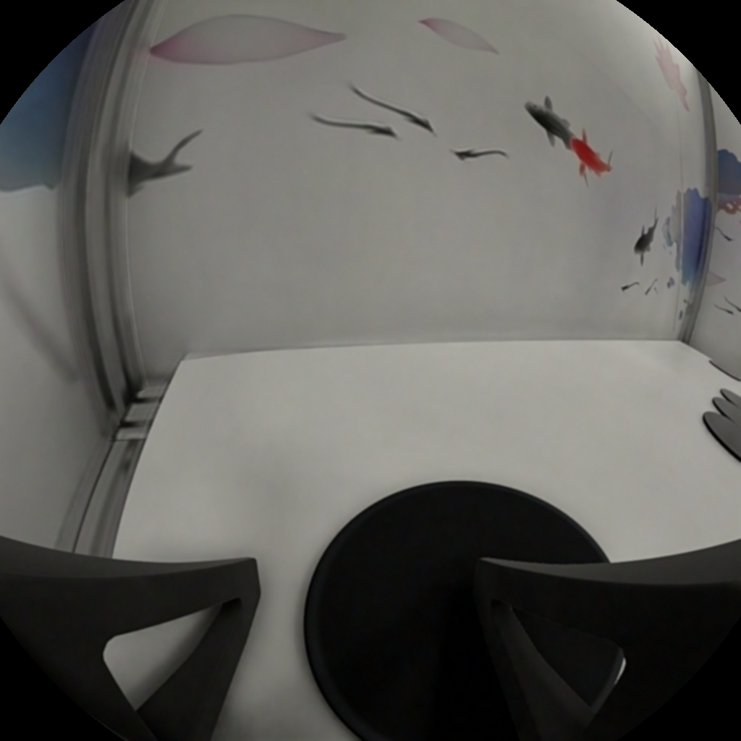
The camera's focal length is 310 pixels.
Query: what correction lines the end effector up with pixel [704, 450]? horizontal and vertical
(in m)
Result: 0.278m right, then 0.002m up.
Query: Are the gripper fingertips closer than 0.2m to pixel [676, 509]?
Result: Yep.
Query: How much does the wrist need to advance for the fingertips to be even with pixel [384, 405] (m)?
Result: 0.098m.
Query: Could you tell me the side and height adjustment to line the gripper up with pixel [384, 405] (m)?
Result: 0.009m right, then 0.053m up.
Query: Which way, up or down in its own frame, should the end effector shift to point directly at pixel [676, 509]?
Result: Down.
